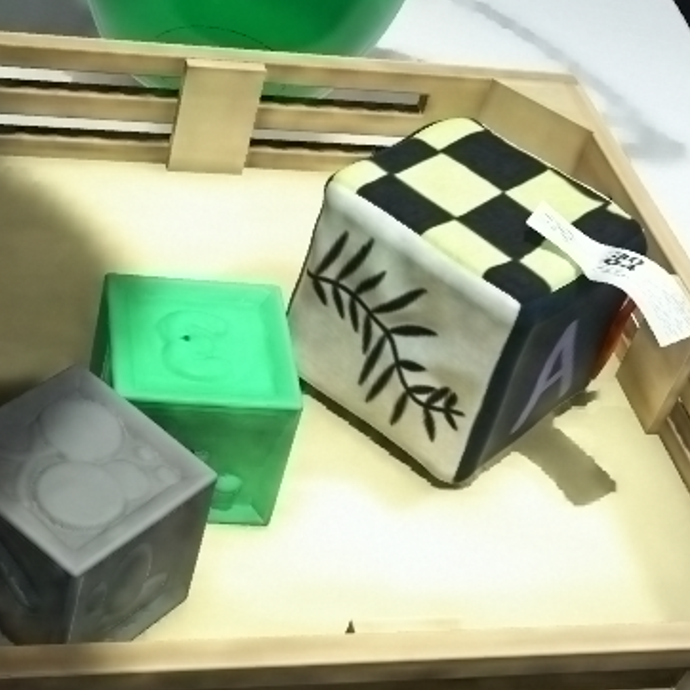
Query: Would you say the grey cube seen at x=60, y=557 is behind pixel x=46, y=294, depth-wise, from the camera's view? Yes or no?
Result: No
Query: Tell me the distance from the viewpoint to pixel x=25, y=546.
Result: 36.4cm
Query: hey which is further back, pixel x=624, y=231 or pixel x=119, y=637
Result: Pixel x=624, y=231
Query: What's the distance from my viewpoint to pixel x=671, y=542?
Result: 48.7cm
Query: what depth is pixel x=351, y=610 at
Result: 43.2cm
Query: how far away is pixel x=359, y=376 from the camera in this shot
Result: 47.9cm
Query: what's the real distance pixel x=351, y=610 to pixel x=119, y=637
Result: 7.2cm
